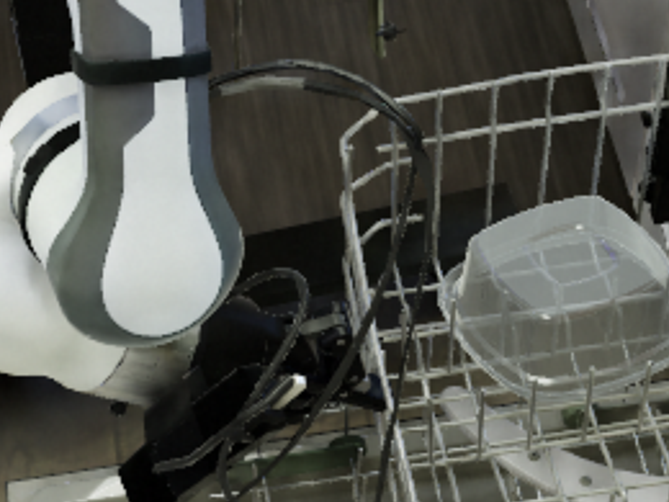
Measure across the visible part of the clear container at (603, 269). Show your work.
True span: about 15.6 cm
Edge pixels: (476, 360), (658, 246)
Span in the image = sqrt((658 - 476)^2 + (360 - 246)^2) = 215 px
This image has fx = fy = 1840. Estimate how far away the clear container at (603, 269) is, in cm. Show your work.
Depth = focal length * true span / span in the image = 1840 * 15.6 / 215 = 133.5 cm
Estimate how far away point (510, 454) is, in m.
1.374
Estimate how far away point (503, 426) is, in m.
1.388
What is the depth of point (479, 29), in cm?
228.1
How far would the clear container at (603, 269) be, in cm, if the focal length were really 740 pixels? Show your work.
Depth = focal length * true span / span in the image = 740 * 15.6 / 215 = 53.7 cm
